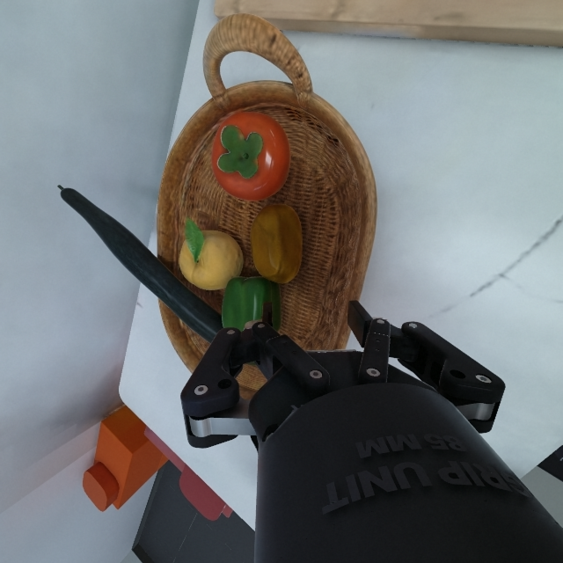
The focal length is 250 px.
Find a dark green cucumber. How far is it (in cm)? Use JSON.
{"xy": [139, 261], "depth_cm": 29.9}
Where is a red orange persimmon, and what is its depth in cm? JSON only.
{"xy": [250, 151], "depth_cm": 24.4}
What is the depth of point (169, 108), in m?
0.492
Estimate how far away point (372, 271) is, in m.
0.291
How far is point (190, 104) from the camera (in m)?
0.355
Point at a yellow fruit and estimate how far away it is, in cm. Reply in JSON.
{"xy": [206, 249], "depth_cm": 29.3}
